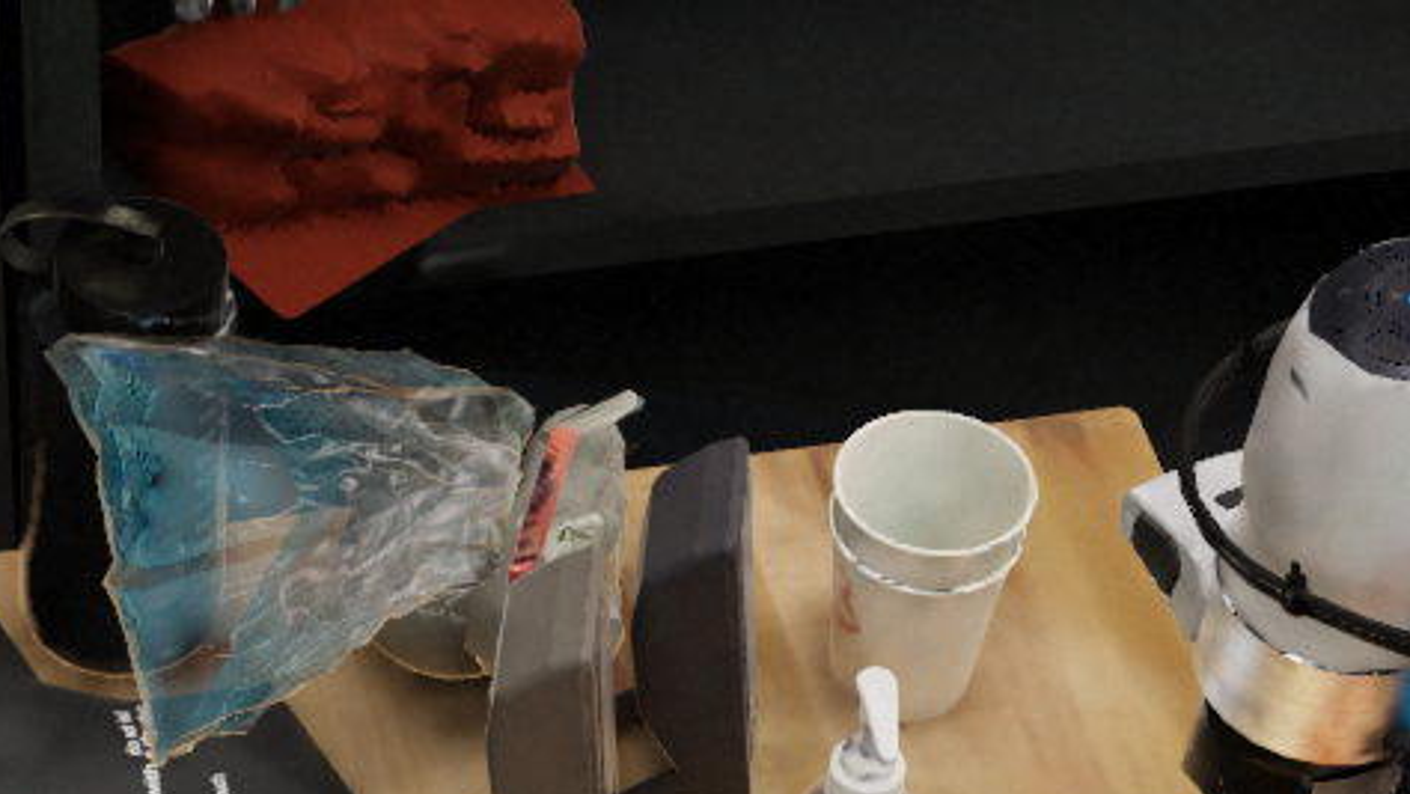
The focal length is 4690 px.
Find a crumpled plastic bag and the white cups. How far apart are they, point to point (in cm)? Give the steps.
Crumpled plastic bag: at (432, 510), depth ≈ 171.7 cm
White cups: at (932, 512), depth ≈ 187.2 cm
Difference across the image ≈ 19.2 cm
Depth difference = 187.2 − 171.7 = 15.5 cm
Straight-line distance = √(difference across the image² + depth difference²) = √(19.2² + 15.5²) = 24.7 cm
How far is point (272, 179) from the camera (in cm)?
248.7
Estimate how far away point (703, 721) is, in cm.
177.3
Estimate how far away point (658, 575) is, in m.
1.716
